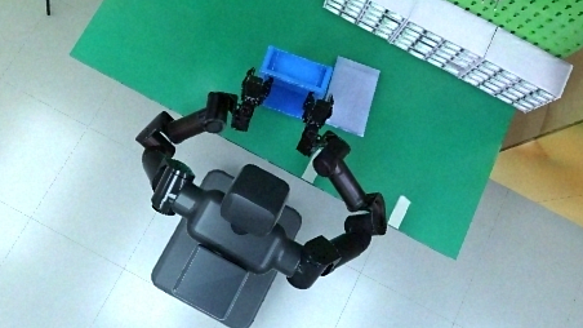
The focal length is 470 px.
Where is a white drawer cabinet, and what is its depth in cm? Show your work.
Pixel: (467, 36)
Opposite edges: (408, 17), (484, 55)
Span in pixels = sqrt((484 - 408)^2 + (55 - 17)^2) = 85 px
Physical span: about 33.1 cm
Depth = focal length * physical span / span in pixels = 470 * 33.1 / 85 = 183.0 cm
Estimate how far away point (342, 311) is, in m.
2.668
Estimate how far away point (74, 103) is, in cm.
279.1
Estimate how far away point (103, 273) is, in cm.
262.2
